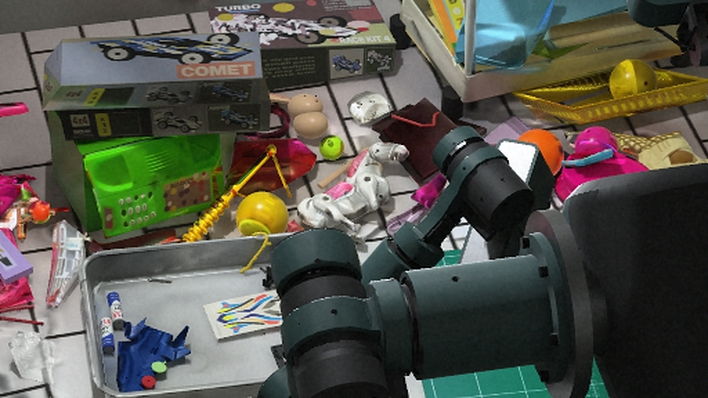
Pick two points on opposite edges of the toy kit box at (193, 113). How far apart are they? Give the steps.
True size: about 23.9 cm
Edge pixels: (68, 140), (269, 97)
Size in the image = sqrt((269 - 68)^2 + (140 - 97)^2) = 206 px
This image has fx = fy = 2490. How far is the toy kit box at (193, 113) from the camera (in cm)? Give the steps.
Depth = focal length * true size / size in the image = 2490 * 23.9 / 206 = 288.9 cm
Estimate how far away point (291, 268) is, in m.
2.099
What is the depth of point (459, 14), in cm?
313.9
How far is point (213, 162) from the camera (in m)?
2.925
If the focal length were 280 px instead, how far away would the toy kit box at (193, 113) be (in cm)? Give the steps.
Depth = focal length * true size / size in the image = 280 * 23.9 / 206 = 32.5 cm
